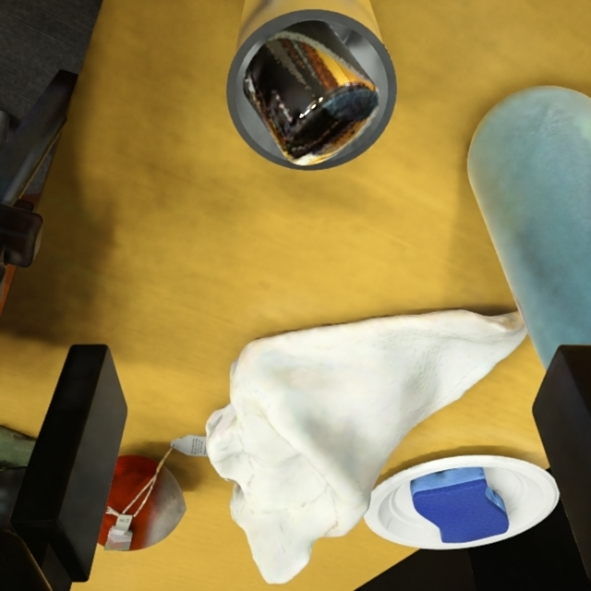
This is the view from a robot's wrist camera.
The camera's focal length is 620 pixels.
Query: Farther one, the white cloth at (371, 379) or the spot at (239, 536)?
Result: the spot at (239, 536)
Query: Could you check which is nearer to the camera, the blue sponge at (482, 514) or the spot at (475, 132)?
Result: the spot at (475, 132)
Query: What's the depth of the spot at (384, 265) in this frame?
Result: roughly 37.4 cm
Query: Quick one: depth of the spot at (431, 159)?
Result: roughly 32.3 cm
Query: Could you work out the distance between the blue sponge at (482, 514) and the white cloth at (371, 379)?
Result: roughly 23.2 cm
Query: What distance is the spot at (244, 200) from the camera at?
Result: roughly 34.0 cm
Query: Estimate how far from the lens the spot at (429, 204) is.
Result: roughly 34.3 cm
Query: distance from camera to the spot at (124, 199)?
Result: roughly 33.8 cm
